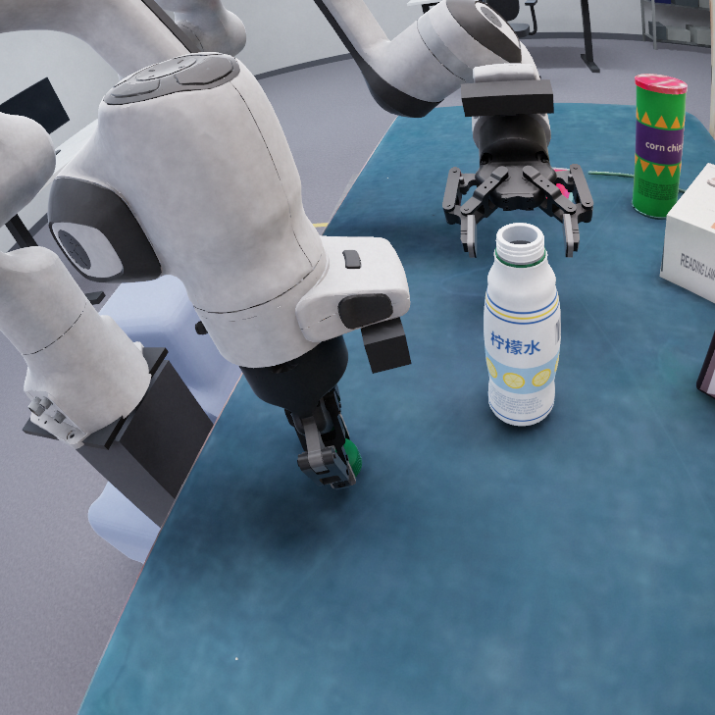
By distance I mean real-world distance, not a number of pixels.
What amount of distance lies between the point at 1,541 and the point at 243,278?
6.163 ft

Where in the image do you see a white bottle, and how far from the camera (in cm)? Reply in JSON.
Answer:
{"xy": [513, 323], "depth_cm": 36.5}

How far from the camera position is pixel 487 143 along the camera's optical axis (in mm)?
473

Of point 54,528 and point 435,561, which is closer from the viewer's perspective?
point 435,561

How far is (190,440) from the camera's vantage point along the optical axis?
2.321ft

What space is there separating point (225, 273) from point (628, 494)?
36.2cm

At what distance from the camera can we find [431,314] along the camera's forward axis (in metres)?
0.593

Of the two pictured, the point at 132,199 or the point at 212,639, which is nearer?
the point at 132,199

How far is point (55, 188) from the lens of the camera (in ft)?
0.840

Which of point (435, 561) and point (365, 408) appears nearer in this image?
point (435, 561)

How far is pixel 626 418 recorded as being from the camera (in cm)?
42.9

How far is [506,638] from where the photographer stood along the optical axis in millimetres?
321

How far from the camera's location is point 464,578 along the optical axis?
0.364 m

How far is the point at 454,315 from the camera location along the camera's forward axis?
583mm

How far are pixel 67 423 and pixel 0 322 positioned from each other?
0.190 metres

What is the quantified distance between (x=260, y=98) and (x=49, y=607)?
1.621 meters

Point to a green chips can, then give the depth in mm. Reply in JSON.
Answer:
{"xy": [662, 121], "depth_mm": 534}

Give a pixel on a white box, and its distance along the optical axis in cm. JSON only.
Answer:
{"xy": [692, 243], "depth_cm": 48.7}

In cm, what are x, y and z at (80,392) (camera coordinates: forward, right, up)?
(55.0, -33.9, -3.8)

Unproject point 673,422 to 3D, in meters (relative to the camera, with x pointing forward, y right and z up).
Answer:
(0.412, 0.303, -0.054)
